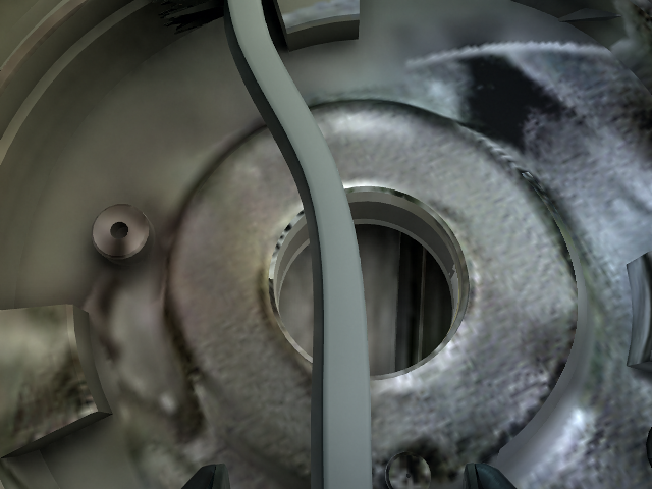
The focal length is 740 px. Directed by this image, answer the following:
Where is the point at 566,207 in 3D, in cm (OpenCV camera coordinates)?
(5.2, -0.8, 15.8)

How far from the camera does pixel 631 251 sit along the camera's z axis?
155 mm

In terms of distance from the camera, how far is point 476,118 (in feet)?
0.54

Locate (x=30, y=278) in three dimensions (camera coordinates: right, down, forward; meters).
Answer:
(-0.062, 0.007, 0.155)

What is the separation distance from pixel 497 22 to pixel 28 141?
0.350ft

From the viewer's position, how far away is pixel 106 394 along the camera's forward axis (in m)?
0.15

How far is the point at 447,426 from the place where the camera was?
0.457 feet

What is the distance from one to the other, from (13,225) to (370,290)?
0.08m

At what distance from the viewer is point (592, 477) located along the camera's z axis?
0.459 feet

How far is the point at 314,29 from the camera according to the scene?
16.2 cm

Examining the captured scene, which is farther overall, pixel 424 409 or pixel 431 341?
pixel 431 341

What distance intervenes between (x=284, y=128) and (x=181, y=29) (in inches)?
1.26

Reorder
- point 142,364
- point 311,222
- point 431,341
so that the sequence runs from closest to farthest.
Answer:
point 311,222, point 142,364, point 431,341

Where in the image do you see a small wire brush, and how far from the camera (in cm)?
(248, 32), 13.3 cm

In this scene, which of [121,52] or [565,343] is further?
[121,52]

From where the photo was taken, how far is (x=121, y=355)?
0.15 metres

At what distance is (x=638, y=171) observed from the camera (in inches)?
6.22

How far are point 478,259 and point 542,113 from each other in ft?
0.13
